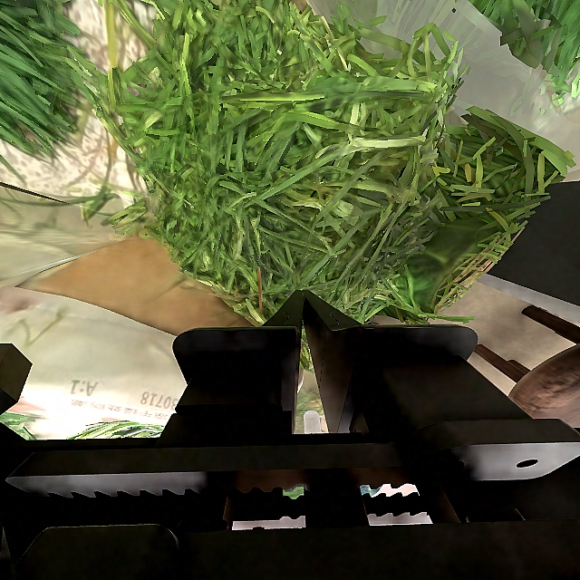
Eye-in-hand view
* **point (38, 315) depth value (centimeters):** 20.2
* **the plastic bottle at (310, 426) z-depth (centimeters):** 62.6
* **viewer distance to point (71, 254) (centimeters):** 27.1
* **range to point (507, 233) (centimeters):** 20.4
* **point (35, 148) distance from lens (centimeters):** 30.2
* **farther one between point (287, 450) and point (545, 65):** point (545, 65)
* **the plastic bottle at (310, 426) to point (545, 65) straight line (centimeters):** 92.3
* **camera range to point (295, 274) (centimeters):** 22.6
